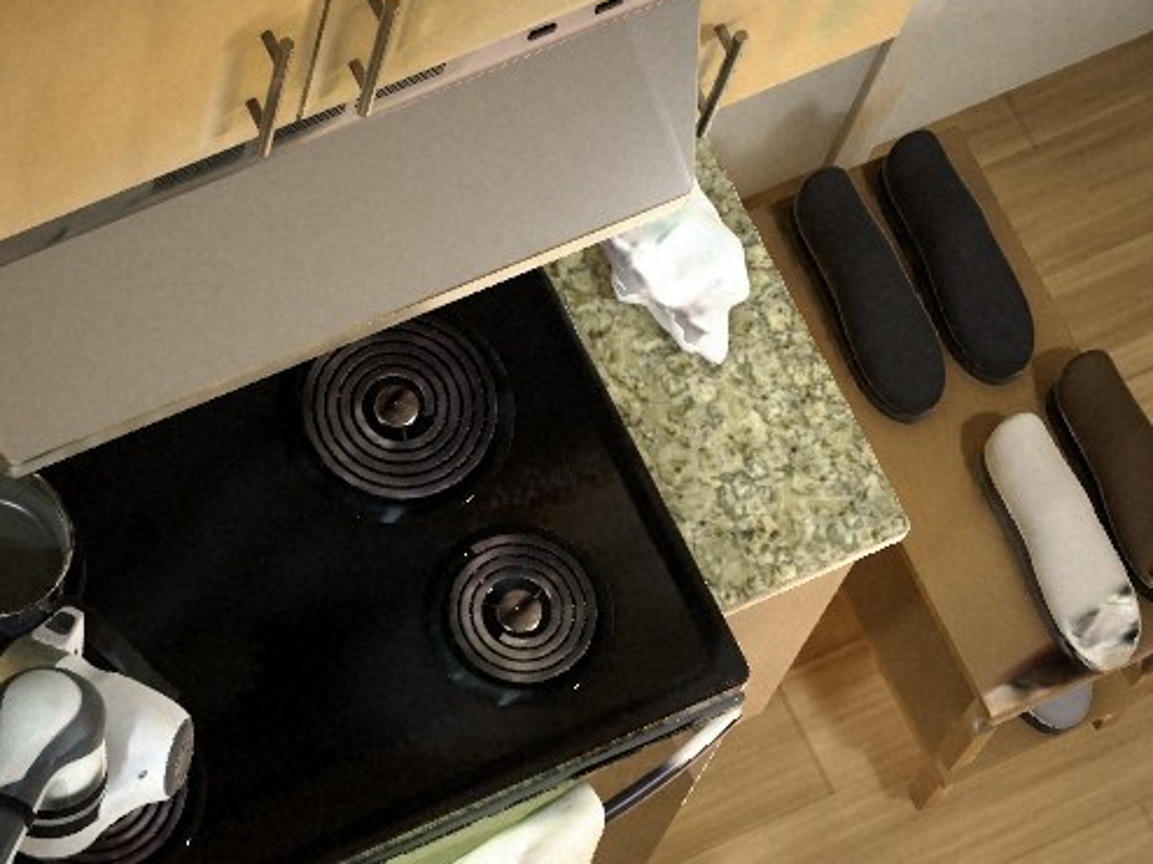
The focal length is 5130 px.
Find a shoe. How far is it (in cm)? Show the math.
Pixel: (1053, 498)
Endpoints: (999, 426), (1119, 667)
Size in pixels = sqrt((1119 - 999)**2 + (667 - 426)**2) = 269 px
Actual size ~ 28.3 cm
Depth = focal length * actual size / size in pixels = 5130 * 28.3 / 269 = 539.7 cm
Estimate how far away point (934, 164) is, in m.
5.507
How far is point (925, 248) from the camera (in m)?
5.498
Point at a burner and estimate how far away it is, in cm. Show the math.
Pixel: (542, 603)
Endpoints: (423, 615), (613, 615)
Size in pixels = 613 - 423 = 190 px
Actual size ~ 18.1 cm
Depth = focal length * actual size / size in pixels = 5130 * 18.1 / 190 = 488.7 cm
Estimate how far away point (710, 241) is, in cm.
498.5
